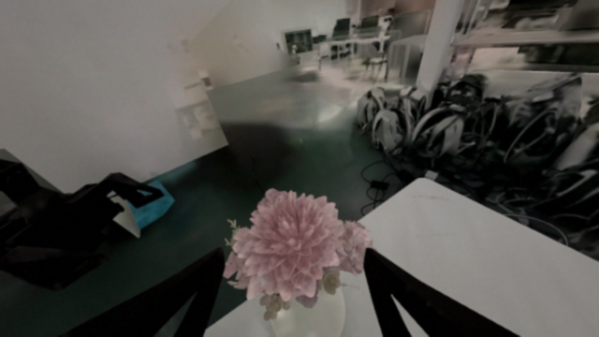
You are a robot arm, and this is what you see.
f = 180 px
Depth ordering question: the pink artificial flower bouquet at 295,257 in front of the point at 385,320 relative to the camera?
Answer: no
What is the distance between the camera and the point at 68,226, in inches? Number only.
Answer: 9.7
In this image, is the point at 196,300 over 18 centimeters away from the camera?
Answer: no
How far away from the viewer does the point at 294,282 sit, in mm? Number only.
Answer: 97
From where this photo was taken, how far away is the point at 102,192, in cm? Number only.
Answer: 26.9
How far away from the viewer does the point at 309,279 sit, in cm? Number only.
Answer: 10.2
